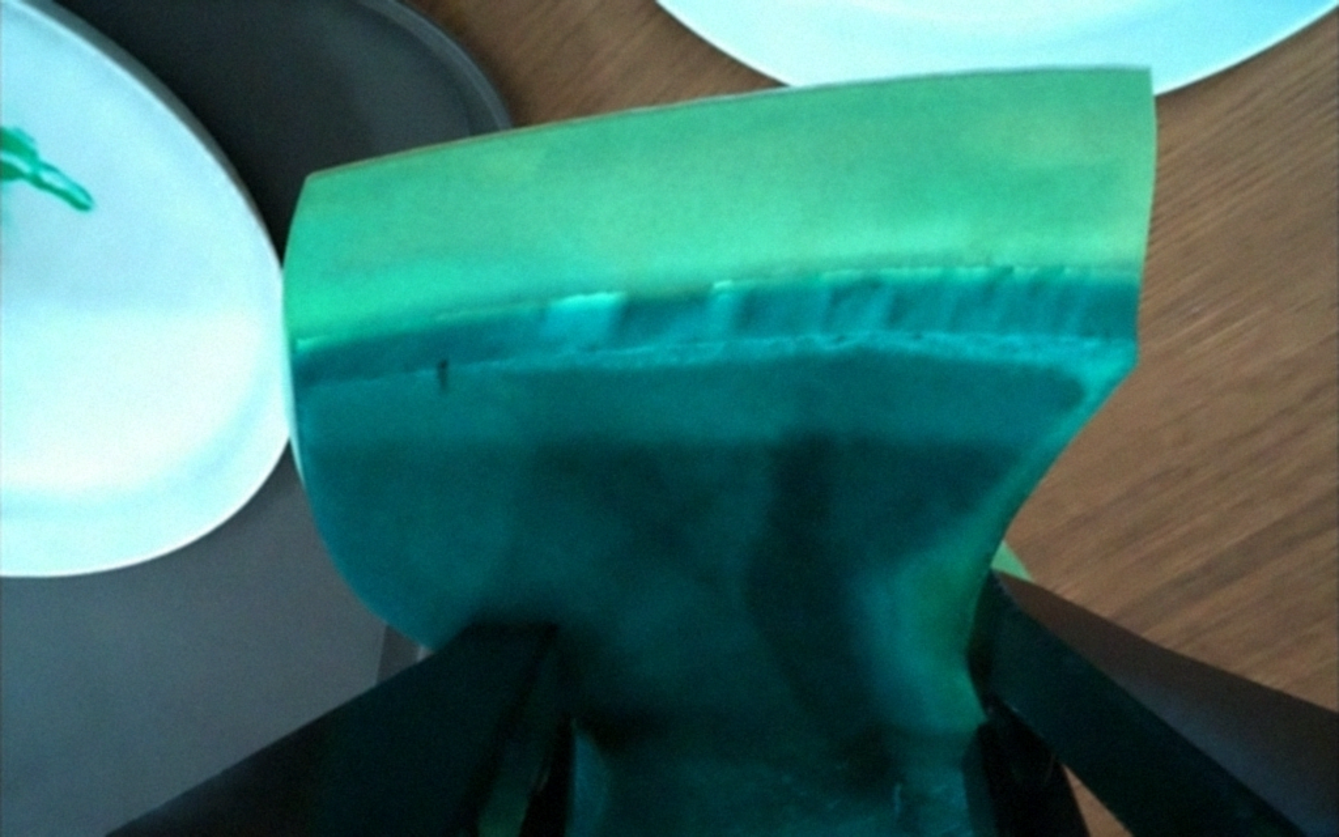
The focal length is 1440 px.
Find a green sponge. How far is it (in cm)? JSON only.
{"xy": [925, 266], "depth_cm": 10.8}
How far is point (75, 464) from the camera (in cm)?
39.3
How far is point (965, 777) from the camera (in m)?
0.15
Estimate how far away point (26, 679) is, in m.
0.47
